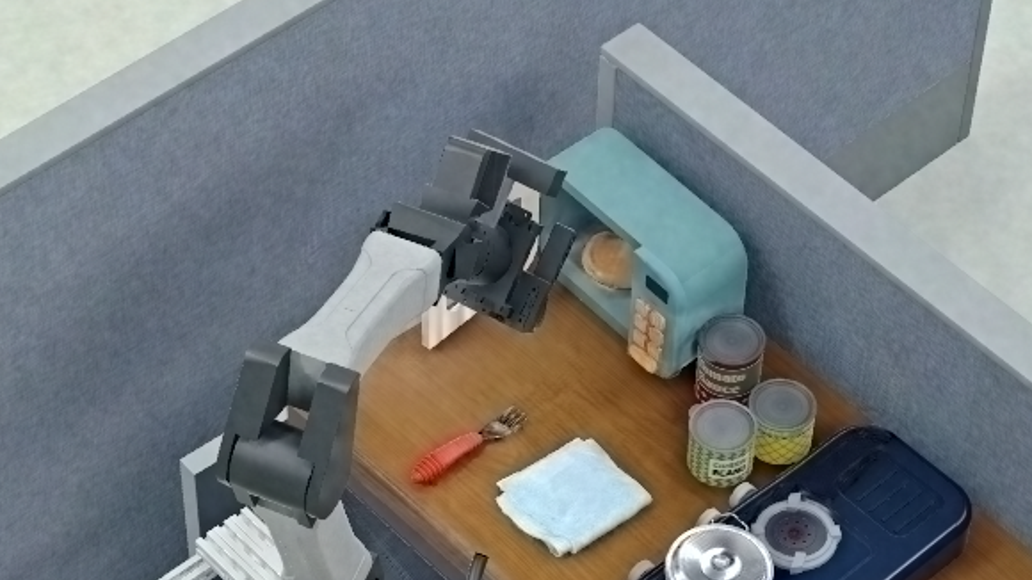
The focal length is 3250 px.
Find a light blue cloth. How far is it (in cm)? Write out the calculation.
Position in the image: (570, 513)
Endpoints: (519, 528), (617, 466)
Apparent span = √((617 − 519)² + (528 − 466)²) = 116 px
Physical span ≈ 11.3 cm
Distance = focal length × physical span / apparent span = 3250 × 11.3 / 116 = 316.6 cm
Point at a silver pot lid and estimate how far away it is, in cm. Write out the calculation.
Position in the image: (717, 554)
Endpoints: (665, 568), (773, 568)
Apparent span = 773 − 665 = 108 px
Physical span ≈ 9.6 cm
Distance = focal length × physical span / apparent span = 3250 × 9.6 / 108 = 288.9 cm
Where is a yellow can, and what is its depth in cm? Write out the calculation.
Position in the image: (796, 411)
Endpoints: (782, 378), (782, 463)
Apparent span = 463 − 378 = 85 px
Physical span ≈ 8.1 cm
Distance = focal length × physical span / apparent span = 3250 × 8.1 / 85 = 309.7 cm
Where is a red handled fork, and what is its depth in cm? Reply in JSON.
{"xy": [438, 463], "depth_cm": 305.0}
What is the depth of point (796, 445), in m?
3.066
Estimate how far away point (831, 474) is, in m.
3.021
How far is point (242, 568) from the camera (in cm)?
297.7
